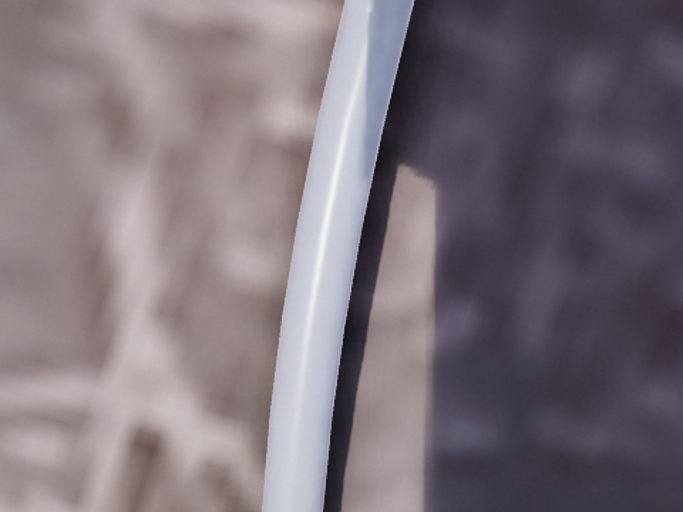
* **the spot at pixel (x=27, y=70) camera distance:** 3.1 inches
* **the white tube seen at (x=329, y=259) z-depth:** 2.9 inches
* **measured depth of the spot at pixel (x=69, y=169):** 3.2 inches
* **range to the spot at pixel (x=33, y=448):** 3.2 inches
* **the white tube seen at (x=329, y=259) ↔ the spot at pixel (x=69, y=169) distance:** 1.1 inches
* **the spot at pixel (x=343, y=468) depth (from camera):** 3.5 inches
